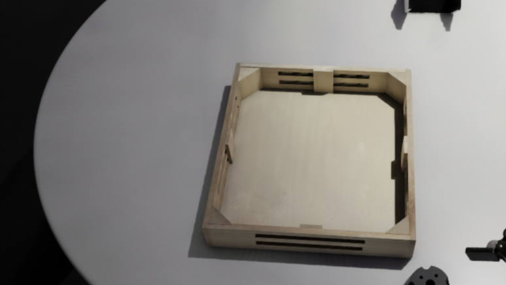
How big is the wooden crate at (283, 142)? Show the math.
Physical size ≈ 28.1 cm
Edge pixels: (217, 152), (413, 163)
Size in the image = √((413 − 217)² + (163 − 152)²) = 196 px
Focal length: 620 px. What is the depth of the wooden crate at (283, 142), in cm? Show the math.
Distance from the camera = focal length × physical size / size in the image = 620 × 28.1 / 196 = 88.9 cm
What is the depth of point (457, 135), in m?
0.959
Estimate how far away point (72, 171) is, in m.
0.937
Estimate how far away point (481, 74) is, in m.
1.036
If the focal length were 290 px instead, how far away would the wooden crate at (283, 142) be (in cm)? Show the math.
Distance from the camera = focal length × physical size / size in the image = 290 × 28.1 / 196 = 41.6 cm
